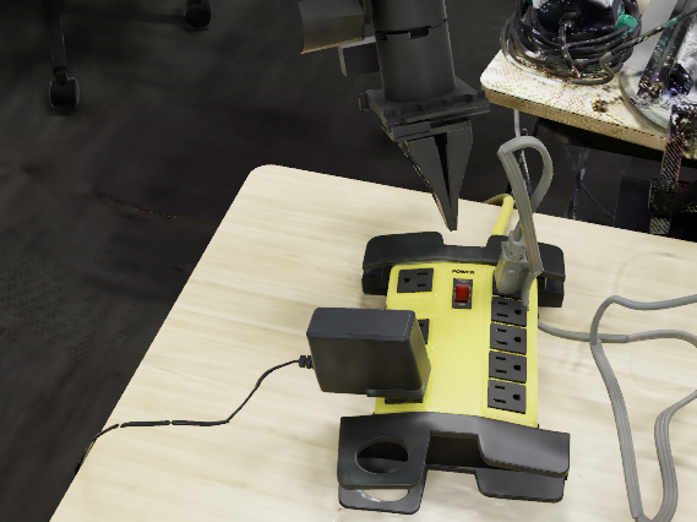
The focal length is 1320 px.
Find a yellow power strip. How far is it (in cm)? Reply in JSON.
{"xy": [486, 379], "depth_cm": 95.5}
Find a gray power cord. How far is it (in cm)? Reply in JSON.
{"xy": [631, 487], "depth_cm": 86.9}
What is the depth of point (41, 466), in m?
2.024
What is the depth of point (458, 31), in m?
2.867
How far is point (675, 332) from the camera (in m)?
0.964
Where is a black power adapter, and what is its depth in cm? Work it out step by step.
Location: (348, 338)
Endpoints: (310, 349), (428, 357)
Size in pixels = sqrt((428 - 310)^2 + (357 - 349)^2) = 118 px
Physical size ≈ 8.5 cm
Distance = focal length * physical size / size in pixels = 1320 * 8.5 / 118 = 95.1 cm
